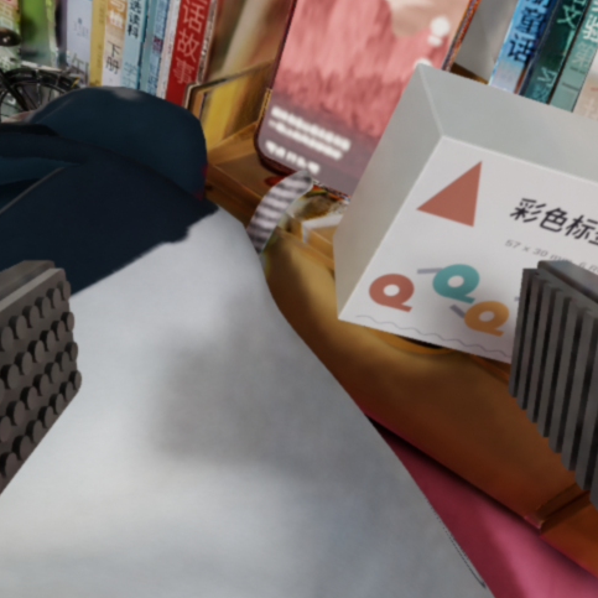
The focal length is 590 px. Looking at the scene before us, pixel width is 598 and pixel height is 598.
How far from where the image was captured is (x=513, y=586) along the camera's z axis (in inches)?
11.24

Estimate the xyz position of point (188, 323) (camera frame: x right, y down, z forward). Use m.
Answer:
(-0.034, 0.008, 0.180)

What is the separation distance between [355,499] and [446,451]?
136 millimetres

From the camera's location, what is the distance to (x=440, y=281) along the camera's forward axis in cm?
22.2

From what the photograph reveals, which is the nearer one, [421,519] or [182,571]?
[182,571]

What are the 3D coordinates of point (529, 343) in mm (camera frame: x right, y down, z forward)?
(36, 7, 91)

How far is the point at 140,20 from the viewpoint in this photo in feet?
0.98

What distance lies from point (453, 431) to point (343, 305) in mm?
109

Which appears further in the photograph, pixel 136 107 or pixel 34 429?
pixel 136 107

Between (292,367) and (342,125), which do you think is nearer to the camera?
(292,367)

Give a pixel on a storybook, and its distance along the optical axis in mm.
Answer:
(140,43), 306 mm

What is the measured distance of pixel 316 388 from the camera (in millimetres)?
212

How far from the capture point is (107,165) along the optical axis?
0.582ft

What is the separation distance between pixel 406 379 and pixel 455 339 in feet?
0.18

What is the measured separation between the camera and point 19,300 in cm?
7.8

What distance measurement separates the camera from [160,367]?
172 mm

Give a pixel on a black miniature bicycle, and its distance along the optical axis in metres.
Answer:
[36,79], 0.335 metres

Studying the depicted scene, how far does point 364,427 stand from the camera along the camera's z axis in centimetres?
21.6

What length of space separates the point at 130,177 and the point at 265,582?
12.2 centimetres
